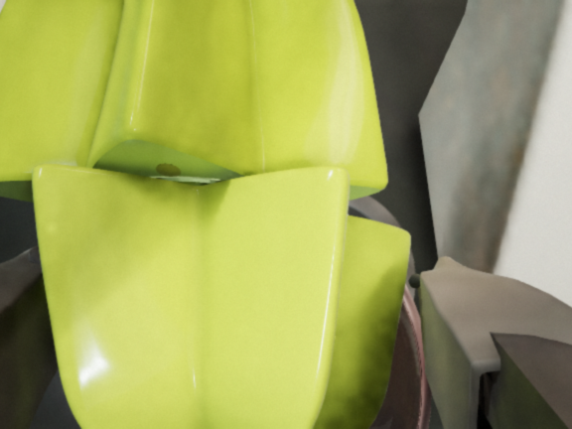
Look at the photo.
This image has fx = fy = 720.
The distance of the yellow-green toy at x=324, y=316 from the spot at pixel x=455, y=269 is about 29 millimetres.
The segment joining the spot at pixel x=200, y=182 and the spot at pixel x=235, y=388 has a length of 23 millimetres.
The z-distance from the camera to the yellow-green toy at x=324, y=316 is 71 millimetres.
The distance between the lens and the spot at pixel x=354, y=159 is 85 millimetres.
